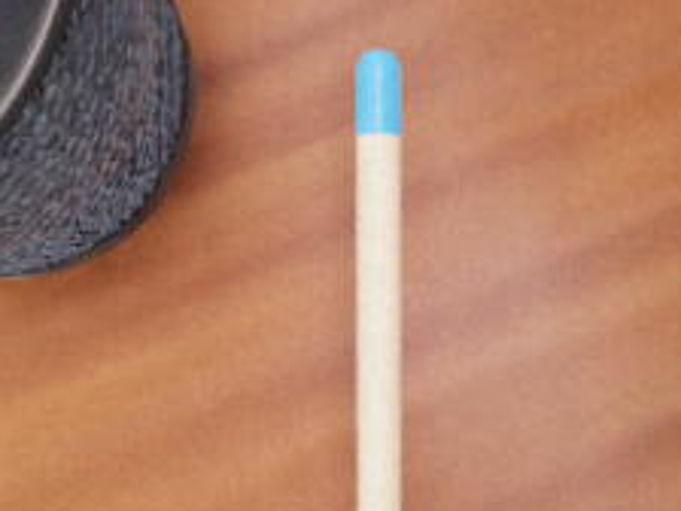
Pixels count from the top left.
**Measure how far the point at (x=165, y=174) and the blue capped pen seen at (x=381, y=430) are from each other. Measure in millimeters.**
Best guess: 77 millimeters.

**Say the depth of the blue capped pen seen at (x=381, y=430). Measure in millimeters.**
It's 167 millimeters away.

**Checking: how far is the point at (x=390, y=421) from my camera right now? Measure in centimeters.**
It's about 16.8 centimeters away.

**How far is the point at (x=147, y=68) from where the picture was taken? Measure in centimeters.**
Around 17.6 centimeters.

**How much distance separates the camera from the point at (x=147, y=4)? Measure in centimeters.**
Looks like 17.1 centimeters.

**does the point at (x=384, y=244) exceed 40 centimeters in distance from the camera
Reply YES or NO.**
NO.

